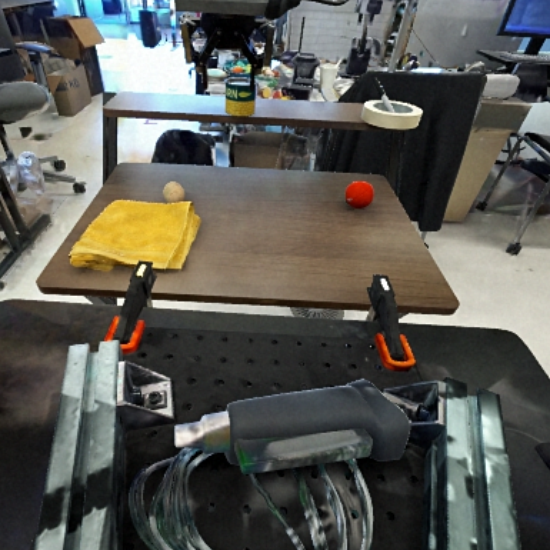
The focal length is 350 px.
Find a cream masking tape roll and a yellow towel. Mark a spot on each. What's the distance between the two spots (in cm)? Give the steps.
Cream masking tape roll: at (406, 120), depth ≈ 67.9 cm
Yellow towel: at (159, 239), depth ≈ 59.7 cm
Difference across the image ≈ 51.6 cm
Depth difference = 67.9 - 59.7 = 8.2 cm
Straight-line distance = sqrt(difference across the image^2 + depth difference^2) = sqrt(51.6^2 + 8.2^2) = 52.2 cm
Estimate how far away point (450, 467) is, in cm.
23.2
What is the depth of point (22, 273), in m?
1.59
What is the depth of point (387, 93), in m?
1.30
